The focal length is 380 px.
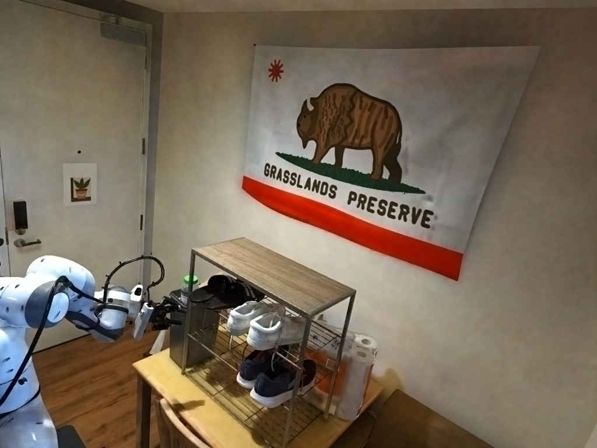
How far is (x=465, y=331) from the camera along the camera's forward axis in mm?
1608

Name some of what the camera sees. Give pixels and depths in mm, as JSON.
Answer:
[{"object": "black slide", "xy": [212, 287], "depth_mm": 1691}, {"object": "white sneaker", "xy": [262, 329], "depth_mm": 1326}, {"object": "shoe rack", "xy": [271, 265], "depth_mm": 1544}]

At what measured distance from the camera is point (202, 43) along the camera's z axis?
2464 mm

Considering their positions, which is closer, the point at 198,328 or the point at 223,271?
the point at 198,328

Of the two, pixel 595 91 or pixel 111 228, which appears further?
pixel 111 228

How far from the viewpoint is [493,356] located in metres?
1.549

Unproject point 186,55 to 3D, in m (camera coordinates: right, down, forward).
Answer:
(-0.764, -1.149, 2.586)

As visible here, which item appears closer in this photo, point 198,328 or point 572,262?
point 572,262

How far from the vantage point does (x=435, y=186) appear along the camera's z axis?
1603 mm

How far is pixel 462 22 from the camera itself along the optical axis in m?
1.460

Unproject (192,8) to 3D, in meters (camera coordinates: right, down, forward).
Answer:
(-0.656, -1.336, 2.356)

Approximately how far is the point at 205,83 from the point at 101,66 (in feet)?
2.265

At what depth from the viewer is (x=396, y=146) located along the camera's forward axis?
169.0 cm

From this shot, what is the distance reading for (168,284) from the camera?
3145 mm

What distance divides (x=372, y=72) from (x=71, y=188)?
83.51 inches

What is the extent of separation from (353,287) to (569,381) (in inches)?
36.86

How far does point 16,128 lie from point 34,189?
1.285 ft

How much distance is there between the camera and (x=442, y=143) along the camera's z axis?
5.119 ft
